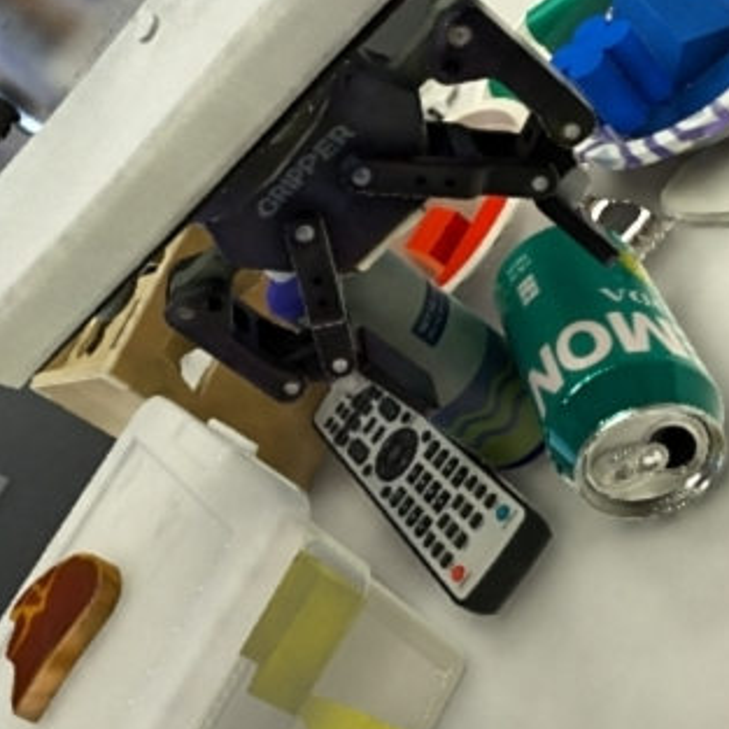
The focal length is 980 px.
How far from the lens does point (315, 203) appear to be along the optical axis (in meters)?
0.30

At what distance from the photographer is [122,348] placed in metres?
0.52

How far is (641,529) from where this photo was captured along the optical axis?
0.38m

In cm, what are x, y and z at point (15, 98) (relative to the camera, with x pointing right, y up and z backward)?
(-9.0, 6.9, -24.1)

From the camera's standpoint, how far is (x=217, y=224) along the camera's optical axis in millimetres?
300

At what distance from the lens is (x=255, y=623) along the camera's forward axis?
332 millimetres

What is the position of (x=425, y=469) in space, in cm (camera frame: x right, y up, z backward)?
(2.7, -4.7, -46.7)

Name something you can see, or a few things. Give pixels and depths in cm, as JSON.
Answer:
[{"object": "remote control", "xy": [497, 550], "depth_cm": 40.3}, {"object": "green can", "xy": [583, 341], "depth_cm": 36.1}]

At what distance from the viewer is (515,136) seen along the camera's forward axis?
1.034 ft

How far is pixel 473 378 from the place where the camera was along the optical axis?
0.41 m

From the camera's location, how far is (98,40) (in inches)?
8.98

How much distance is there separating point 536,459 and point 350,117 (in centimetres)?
21.5
